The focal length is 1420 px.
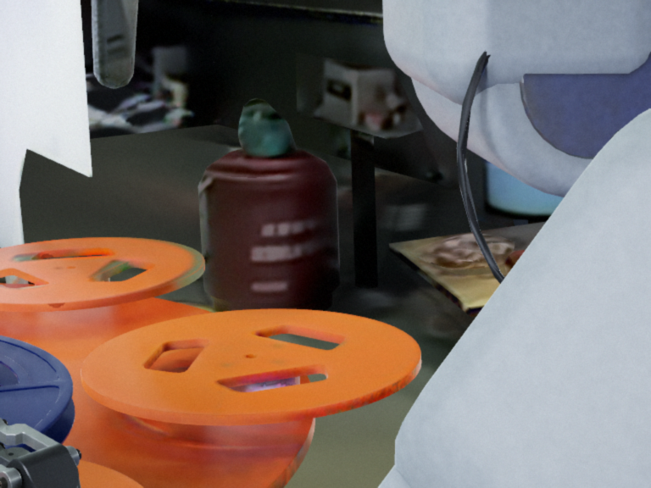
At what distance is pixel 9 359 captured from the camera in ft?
2.852

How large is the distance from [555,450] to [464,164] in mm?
392

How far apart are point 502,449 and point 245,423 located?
59.7cm

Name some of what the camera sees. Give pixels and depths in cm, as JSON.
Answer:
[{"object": "orange disc", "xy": [67, 275], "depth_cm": 145.3}]

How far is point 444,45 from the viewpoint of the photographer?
0.845m

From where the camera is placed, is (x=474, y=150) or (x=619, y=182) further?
(x=474, y=150)

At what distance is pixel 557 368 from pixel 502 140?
16.58 inches

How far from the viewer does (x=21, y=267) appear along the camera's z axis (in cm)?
149.5

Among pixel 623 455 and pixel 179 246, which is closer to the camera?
pixel 623 455

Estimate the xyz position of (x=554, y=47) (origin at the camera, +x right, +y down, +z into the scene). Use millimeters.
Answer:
(136, -116, 839)

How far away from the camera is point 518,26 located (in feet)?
2.734

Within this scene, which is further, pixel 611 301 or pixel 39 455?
pixel 39 455

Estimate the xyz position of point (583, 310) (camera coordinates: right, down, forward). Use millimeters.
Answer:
(81, 21, 447)

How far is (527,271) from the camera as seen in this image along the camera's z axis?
46.0 centimetres

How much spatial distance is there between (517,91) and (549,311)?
0.414m

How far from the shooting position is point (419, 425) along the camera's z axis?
473 mm

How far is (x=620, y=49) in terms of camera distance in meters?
0.845

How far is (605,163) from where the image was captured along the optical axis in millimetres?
452
